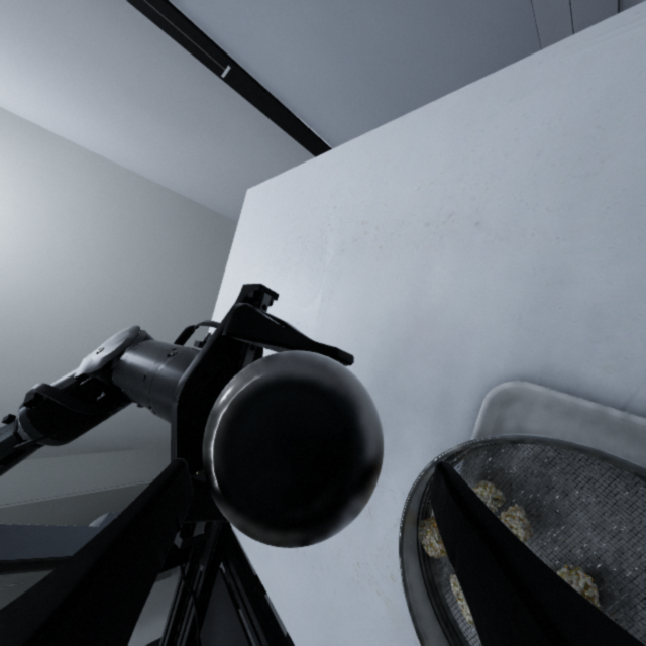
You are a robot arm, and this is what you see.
[request] The metal cup at x=271, y=447 is how far from the silver metal sieve at x=433, y=600?
[reply] roughly 25.6 cm
[request] Give me the depth of the silver metal sieve at x=433, y=600.
[reply] roughly 22.6 cm
[request] How far away from the viewer does the metal cup at x=271, y=447 sit?
[reply] roughly 9.4 cm
[request] How far back from pixel x=258, y=410 is pixel x=429, y=537 along the optical axis?
[reply] roughly 12.4 cm
[request] Estimate the distance from the camera to pixel x=98, y=588.
[reply] roughly 6.8 cm
[request] What's the camera depth reading for pixel x=530, y=568?
[reply] roughly 6.8 cm
[request] I need to know: is pixel x=614, y=4 nearer the camera than pixel x=631, y=562 is? True or false?
[reply] false
